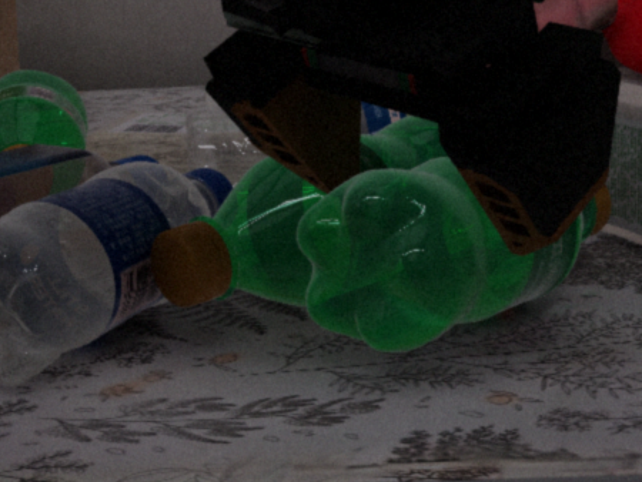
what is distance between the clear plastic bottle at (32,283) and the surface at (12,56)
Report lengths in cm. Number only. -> 43.7
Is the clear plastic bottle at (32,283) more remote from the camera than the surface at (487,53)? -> Yes
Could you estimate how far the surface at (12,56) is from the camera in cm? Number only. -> 84.6
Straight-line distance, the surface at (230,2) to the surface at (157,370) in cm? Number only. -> 13.7
